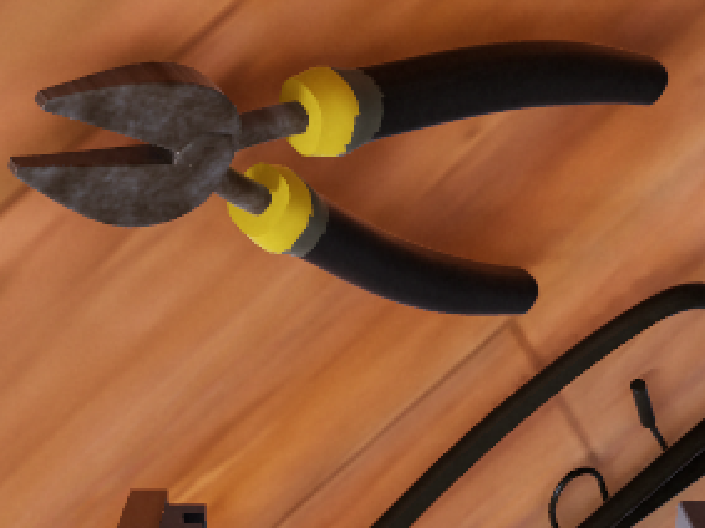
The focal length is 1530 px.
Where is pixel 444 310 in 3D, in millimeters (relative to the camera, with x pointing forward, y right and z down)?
(477, 29, 14)

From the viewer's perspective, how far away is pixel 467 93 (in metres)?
0.416

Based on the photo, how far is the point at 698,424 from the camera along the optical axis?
2.216 feet

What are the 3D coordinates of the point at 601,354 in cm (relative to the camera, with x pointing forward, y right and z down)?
(56.0, 9.1, 3.3)

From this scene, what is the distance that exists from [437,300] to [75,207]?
141mm

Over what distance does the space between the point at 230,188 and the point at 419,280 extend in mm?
87

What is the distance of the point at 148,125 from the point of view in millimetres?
363

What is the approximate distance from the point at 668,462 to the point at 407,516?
0.508ft

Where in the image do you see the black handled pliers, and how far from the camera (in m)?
(158, 190), 0.377 m

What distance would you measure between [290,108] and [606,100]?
11.3 cm

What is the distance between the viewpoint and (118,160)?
0.367 meters

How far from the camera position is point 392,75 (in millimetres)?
406

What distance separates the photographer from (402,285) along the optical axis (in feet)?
1.490

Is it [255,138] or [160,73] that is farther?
[255,138]

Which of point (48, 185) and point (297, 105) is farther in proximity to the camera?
point (297, 105)

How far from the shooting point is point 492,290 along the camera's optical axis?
487 millimetres

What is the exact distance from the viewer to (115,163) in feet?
1.201

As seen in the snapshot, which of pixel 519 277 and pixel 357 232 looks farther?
pixel 519 277
